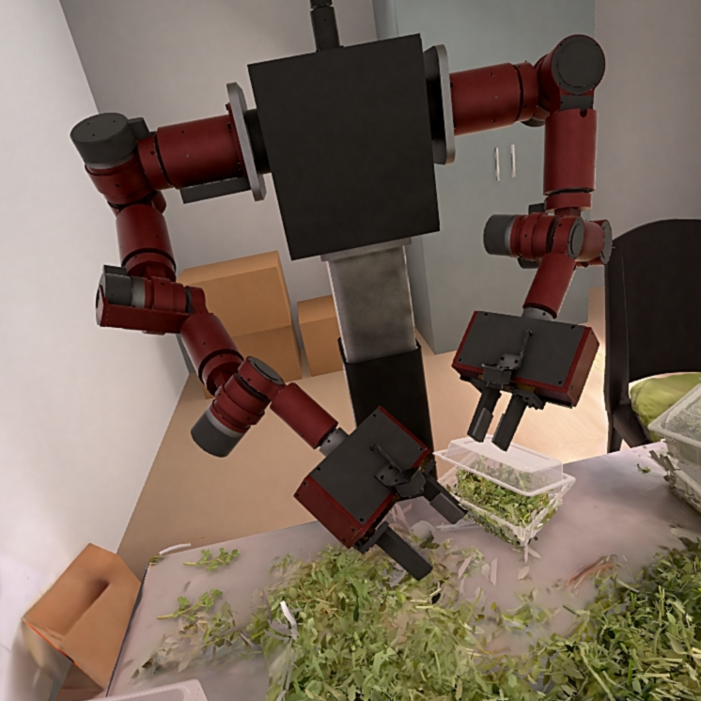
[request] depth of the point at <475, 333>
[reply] It's 63.8 centimeters away.
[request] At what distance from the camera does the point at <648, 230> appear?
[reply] Its depth is about 134.0 centimeters.
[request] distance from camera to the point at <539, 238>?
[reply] About 64.1 centimeters.
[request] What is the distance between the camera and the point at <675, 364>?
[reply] It's 141.4 centimeters away.
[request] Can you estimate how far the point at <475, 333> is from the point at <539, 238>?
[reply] About 14.9 centimeters, straight-line.
